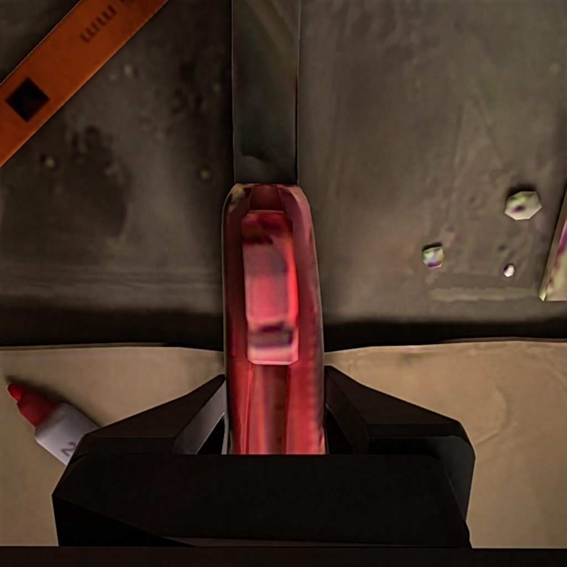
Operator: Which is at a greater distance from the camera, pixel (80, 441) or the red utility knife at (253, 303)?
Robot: the red utility knife at (253, 303)
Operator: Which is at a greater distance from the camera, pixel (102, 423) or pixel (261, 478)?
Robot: pixel (102, 423)
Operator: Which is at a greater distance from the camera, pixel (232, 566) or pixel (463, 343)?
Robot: pixel (463, 343)
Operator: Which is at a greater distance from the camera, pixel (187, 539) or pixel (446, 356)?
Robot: pixel (446, 356)
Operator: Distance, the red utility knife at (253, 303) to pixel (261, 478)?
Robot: 67 mm
